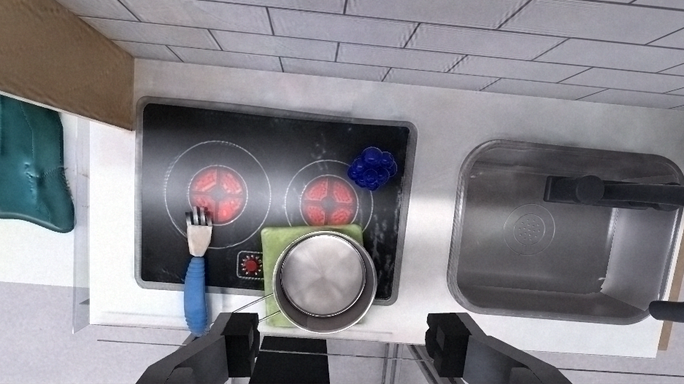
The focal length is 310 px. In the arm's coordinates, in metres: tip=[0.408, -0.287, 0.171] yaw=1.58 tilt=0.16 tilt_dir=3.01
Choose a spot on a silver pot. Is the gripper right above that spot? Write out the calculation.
Silver pot: at (332, 275)
Spot straight below the gripper: (324, 242)
Offset right in the picture ≈ 0.008 m
Offset up in the picture ≈ -0.035 m
Picture right, in the arm's axes = (cos(yaw), sin(yaw)) = (cos(1.58), sin(1.58)) = (-0.009, 1.000)
Picture up, in the arm's axes = (-sin(yaw), cos(yaw)) = (-1.000, -0.009)
Move = offset right × picture right + offset up × picture up = 0.008 × (-0.009, 1.000) + (-0.035) × (-1.000, -0.009) = (0.035, 0.008) m
Goal = tip + move = (0.408, -0.287) + (0.035, 0.008) = (0.443, -0.279) m
Length of the move = √(0.035² + 0.008²) = 0.036 m
Lined up (within 0.02 m)? 0.036 ≥ 0.02, so no
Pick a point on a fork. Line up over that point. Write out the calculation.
Fork: at (196, 277)
Spot straight below the gripper: (324, 242)
Offset right in the picture ≈ -0.130 m
Offset up in the picture ≈ -0.035 m
Picture right, in the arm's axes = (cos(yaw), sin(yaw)) = (cos(1.58), sin(1.58)) = (-0.009, 1.000)
Picture up, in the arm's axes = (-sin(yaw), cos(yaw)) = (-1.000, -0.009)
Move = offset right × picture right + offset up × picture up = -0.130 × (-0.009, 1.000) + (-0.035) × (-1.000, -0.009) = (0.036, -0.130) m
Goal = tip + move = (0.408, -0.287) + (0.036, -0.130) = (0.444, -0.417) m
Length of the move = √(0.036² + (-0.130)²) = 0.135 m
Lined up to begin with (within 0.02 m)? 0.135 ≥ 0.02, so no
